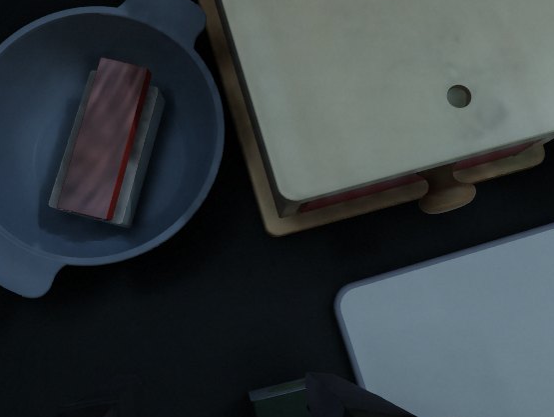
the surface at x=477, y=127 distance from lens:
0.24 metres
the toy salmon slice located at x=112, y=153 depth (from camera):
0.29 metres
the surface at x=28, y=299 observed depth:
0.32 metres
sensor-to-surface at x=208, y=201 distance:
0.33 metres
range to the surface at x=454, y=298:
0.33 metres
